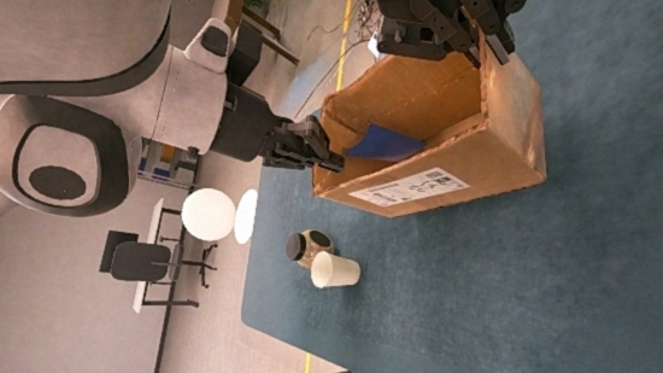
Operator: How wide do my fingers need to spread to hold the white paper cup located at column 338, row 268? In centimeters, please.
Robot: 6.0 centimeters
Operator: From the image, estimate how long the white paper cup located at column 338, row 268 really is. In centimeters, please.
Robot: 10.0 centimeters
